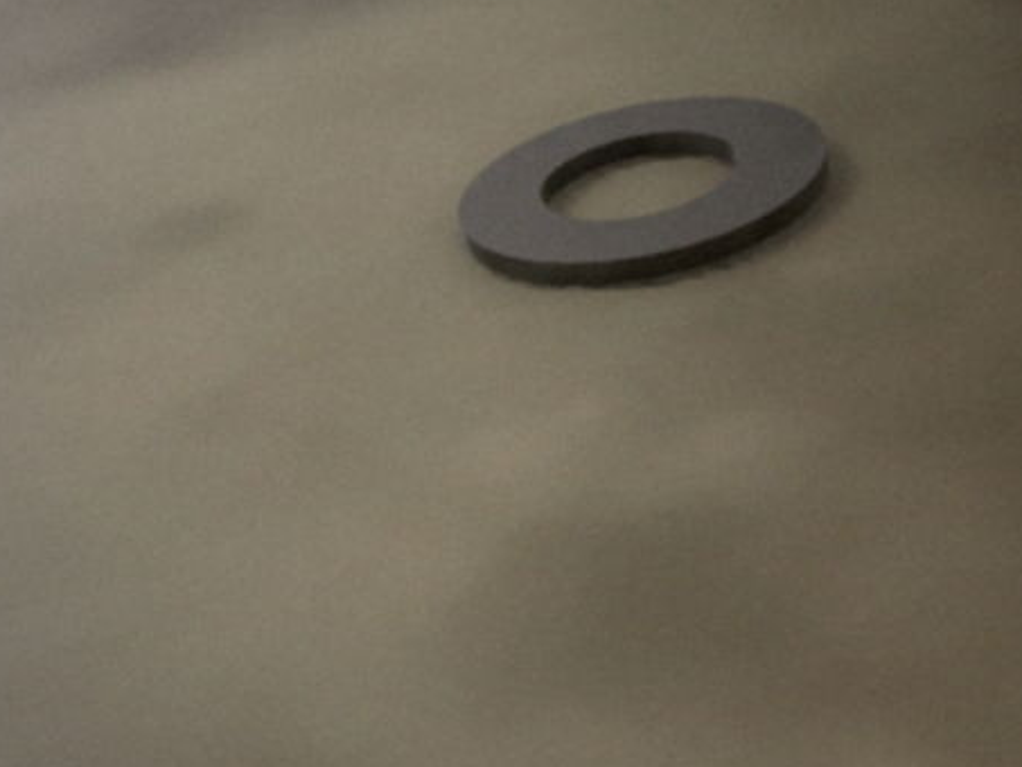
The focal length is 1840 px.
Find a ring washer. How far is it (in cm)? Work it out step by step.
Pixel: (682, 235)
Edge pixels: (462, 231), (827, 150)
Span in the image = sqrt((827 - 462)^2 + (231 - 150)^2) = 374 px
True span ≈ 4.4 cm
Distance = focal length * true span / span in the image = 1840 * 4.4 / 374 = 21.6 cm
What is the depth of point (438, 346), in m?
0.21
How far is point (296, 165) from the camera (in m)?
0.27
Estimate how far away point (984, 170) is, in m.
0.21
